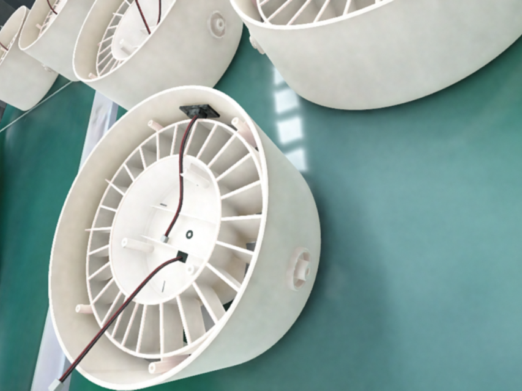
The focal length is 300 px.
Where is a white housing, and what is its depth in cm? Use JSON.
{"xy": [174, 237], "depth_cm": 17.9}
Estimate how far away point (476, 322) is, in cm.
11.1
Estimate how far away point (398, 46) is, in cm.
11.8
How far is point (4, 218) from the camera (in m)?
0.38
